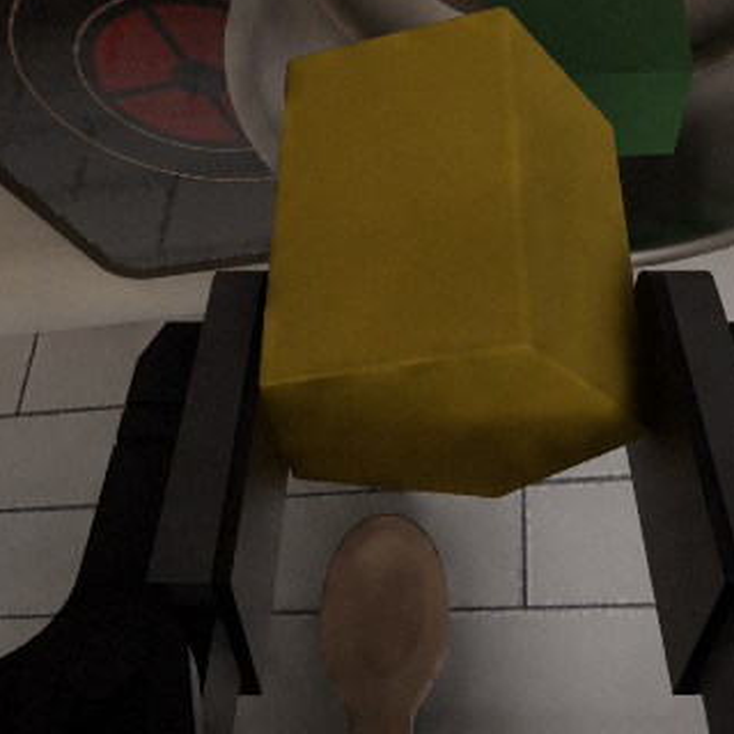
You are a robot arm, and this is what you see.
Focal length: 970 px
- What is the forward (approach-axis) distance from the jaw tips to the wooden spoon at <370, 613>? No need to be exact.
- 5 centimetres along the approach axis.
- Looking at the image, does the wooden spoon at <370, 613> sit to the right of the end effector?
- nope
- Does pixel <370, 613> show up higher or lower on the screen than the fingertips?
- Pixel <370, 613> is lower in the frame.
